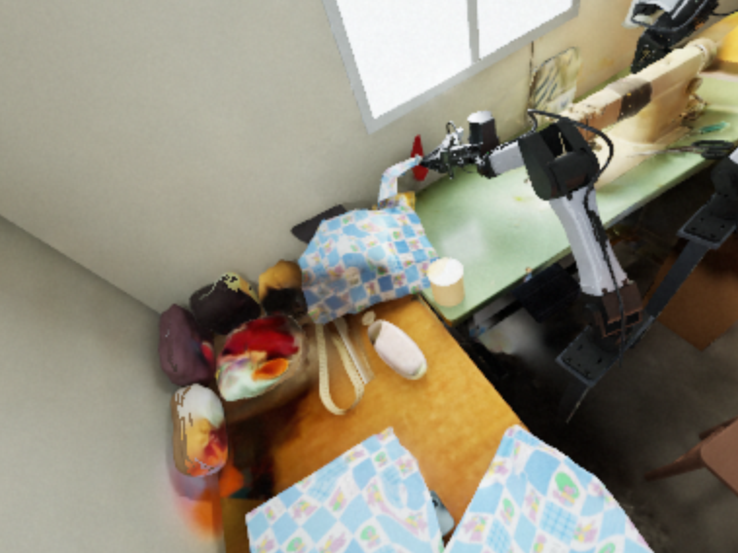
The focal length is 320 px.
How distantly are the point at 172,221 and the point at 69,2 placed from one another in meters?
0.431

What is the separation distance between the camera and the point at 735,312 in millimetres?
994

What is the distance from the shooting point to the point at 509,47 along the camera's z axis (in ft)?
3.068

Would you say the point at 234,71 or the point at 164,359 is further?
the point at 164,359

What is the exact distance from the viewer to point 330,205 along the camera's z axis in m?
1.025

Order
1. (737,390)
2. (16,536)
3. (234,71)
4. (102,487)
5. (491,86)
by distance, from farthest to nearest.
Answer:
(737,390) → (491,86) → (234,71) → (102,487) → (16,536)

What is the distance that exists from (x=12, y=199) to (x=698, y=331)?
2.068 metres

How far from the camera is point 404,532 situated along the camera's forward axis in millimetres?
558

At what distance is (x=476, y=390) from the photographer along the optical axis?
690 millimetres

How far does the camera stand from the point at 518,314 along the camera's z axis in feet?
4.971

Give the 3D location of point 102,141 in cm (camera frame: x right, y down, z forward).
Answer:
(-55.6, -28.4, 69.1)

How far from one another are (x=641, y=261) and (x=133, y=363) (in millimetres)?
2009

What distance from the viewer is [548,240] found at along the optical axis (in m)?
0.843

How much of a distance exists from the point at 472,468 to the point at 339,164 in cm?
83.4

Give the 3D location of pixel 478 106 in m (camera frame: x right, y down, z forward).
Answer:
(0.364, -0.560, 1.034)

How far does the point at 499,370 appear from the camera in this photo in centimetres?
135.5

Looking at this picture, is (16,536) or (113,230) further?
(113,230)
